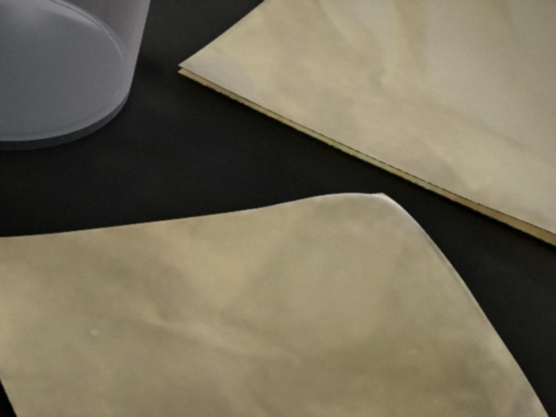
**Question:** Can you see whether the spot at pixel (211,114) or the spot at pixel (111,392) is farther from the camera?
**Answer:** spot at pixel (211,114)

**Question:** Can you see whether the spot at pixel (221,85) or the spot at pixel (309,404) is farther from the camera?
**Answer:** spot at pixel (221,85)

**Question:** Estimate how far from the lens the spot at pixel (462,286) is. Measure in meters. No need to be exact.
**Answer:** 0.58

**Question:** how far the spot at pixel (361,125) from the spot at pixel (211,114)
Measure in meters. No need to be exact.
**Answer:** 0.04

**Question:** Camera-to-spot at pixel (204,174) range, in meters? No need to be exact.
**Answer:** 0.62

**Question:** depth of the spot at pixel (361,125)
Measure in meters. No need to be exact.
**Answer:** 0.64

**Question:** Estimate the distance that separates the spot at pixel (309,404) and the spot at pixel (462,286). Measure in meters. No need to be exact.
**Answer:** 0.05

